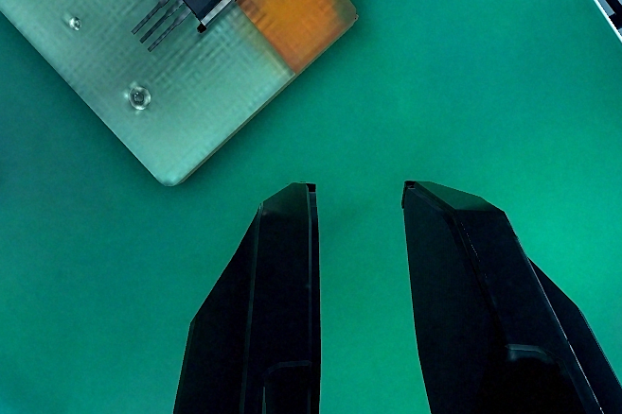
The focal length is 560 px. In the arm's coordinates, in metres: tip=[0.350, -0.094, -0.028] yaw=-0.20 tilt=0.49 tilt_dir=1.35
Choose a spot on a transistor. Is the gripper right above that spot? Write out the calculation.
Transistor: pixel (200, 10)
Going straight down, the gripper lands at: (349, 180)
Gap right in the image ≈ -0.035 m
Gap up in the image ≈ 0.038 m
Image right, in the arm's axes = (cos(yaw), sin(yaw)) = (cos(-0.20), sin(-0.20)) = (0.980, -0.199)
Image up, in the arm's axes = (-sin(yaw), cos(yaw)) = (0.199, 0.980)
Move = gap right × image right + gap up × image up = -0.035 × (0.980, -0.199) + 0.038 × (0.199, 0.980) = (-0.027, 0.044) m
Target = tip + move = (0.350, -0.094) + (-0.027, 0.044) = (0.323, -0.050) m
Distance to move = √((-0.027)² + 0.044²) = 0.052 m
Lined up (within 0.02 m)? 0.052 ≥ 0.02, so no
